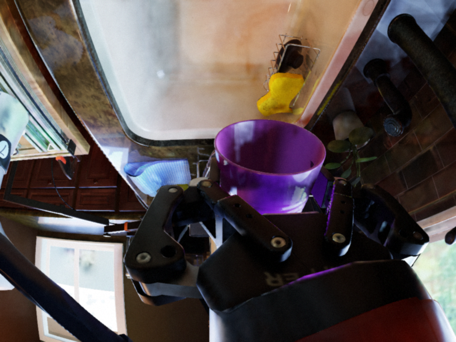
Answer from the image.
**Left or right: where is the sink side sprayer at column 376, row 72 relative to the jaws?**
Right, no doubt.

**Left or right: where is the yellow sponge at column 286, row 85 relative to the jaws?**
Right, no doubt.

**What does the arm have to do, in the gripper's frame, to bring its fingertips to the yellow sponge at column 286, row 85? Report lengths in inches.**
In the gripper's frame, the offset from the fingertips to the yellow sponge at column 286, row 85 is 3.9 inches right, 1.7 inches up and 11.2 inches forward.

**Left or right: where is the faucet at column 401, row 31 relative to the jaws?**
Right, no doubt.

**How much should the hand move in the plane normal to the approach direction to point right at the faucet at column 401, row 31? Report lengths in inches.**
The sideways and vertical offset from the gripper's axis to the faucet at column 401, row 31 is 8.7 inches right and 6.4 inches up.

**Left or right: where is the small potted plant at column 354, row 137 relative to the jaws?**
Right, no doubt.

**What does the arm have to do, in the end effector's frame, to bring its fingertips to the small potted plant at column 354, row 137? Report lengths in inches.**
You'd move 8.2 inches right, 1.2 inches down and 7.1 inches forward.

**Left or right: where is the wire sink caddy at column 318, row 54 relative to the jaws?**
Right, no doubt.

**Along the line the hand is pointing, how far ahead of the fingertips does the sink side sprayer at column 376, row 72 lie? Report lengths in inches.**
I'd say 6.2 inches.

